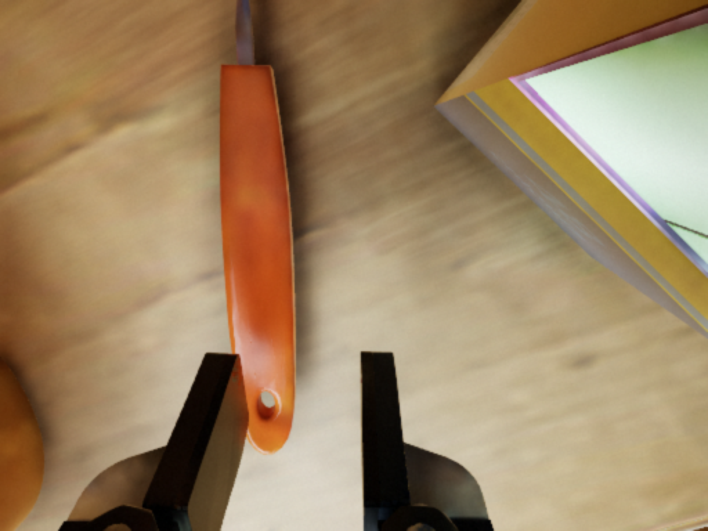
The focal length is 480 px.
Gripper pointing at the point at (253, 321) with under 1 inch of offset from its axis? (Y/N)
Y

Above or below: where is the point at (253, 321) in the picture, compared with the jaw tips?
above

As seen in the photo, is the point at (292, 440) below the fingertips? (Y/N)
Y

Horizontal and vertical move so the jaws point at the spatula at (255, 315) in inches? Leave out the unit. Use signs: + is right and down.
(-0.5, -0.3)

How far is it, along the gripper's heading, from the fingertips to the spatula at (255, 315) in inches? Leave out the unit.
0.7

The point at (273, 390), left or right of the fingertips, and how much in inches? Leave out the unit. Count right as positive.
-0.4

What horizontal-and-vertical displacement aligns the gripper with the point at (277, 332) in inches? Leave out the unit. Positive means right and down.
(-0.3, -0.1)

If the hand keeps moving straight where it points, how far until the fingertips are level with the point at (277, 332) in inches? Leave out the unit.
0.6

